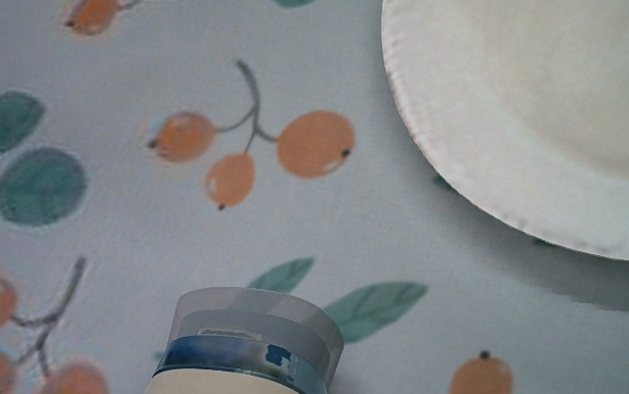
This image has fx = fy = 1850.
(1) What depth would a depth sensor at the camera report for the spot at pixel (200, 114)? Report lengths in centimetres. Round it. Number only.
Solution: 66
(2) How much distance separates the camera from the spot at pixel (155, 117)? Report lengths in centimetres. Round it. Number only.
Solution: 66
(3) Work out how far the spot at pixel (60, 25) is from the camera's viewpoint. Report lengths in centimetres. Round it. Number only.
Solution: 70
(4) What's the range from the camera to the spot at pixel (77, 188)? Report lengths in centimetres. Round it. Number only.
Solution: 65
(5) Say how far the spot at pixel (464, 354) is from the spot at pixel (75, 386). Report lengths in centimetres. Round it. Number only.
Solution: 13
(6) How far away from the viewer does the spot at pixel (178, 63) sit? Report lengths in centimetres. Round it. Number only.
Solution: 68
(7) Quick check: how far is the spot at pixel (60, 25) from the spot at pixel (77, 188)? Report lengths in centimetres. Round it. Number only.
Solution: 8
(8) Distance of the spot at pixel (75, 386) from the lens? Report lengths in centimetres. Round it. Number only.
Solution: 60
